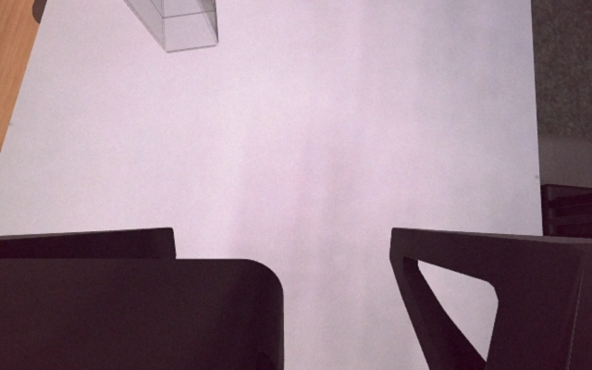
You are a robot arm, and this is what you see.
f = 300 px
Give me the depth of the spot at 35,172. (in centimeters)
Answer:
Around 28.0 cm.
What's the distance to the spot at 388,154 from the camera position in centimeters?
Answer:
It's about 26.9 cm away.
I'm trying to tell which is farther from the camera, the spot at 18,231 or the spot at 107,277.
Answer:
I think the spot at 18,231.
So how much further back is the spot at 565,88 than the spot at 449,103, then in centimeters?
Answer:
I'd say 66.6 cm.
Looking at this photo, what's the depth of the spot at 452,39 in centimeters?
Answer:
Roughly 28.7 cm from the viewpoint.
